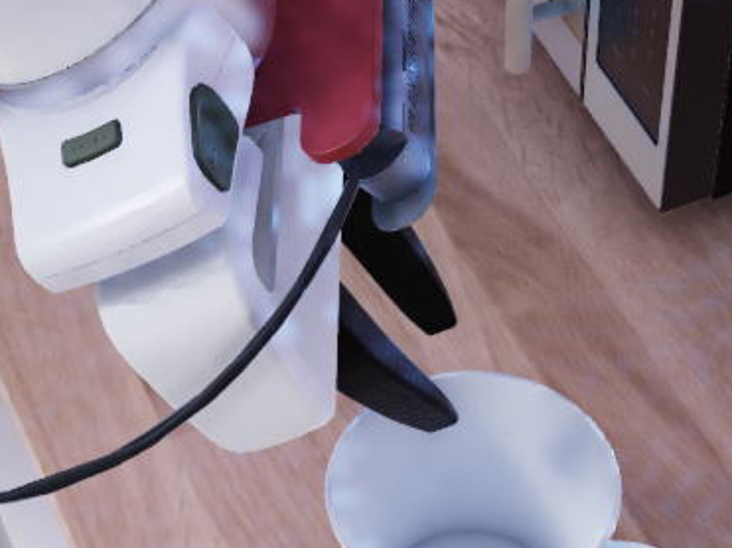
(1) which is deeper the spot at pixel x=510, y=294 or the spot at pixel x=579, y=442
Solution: The more distant is the spot at pixel x=510, y=294.
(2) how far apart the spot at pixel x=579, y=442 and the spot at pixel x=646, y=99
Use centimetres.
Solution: Roughly 19.5 cm in a straight line.
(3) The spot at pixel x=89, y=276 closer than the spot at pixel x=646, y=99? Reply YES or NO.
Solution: YES
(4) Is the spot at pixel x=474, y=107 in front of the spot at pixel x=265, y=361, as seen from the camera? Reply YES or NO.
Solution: NO
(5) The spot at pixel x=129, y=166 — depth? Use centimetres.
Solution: Approximately 65.0 cm.
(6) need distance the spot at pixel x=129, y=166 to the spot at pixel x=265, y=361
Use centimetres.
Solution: Close to 7.2 cm.
